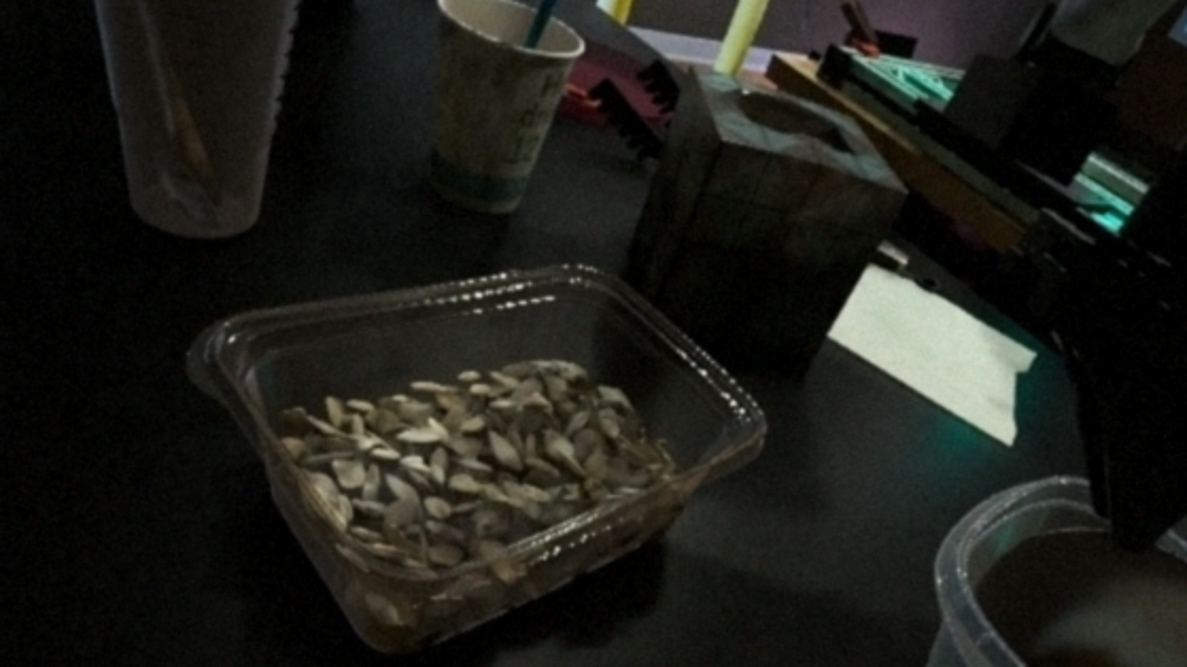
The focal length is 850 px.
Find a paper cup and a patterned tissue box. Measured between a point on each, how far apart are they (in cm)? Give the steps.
Paper cup: pixel (487, 168), depth ~ 52.8 cm
Patterned tissue box: pixel (731, 253), depth ~ 46.3 cm
Difference in the image plane ~ 16.1 cm
Depth difference = 52.8 - 46.3 = 6.5 cm
Total distance = sqrt(difference in the image plane**2 + depth difference**2) = sqrt(16.1**2 + 6.5**2) = 17.4 cm
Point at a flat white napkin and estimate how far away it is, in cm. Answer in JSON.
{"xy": [926, 340], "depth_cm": 62.8}
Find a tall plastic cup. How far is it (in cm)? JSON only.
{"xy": [190, 32], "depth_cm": 35.5}
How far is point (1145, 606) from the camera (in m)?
0.363
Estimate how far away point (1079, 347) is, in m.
0.283
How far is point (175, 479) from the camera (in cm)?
31.6
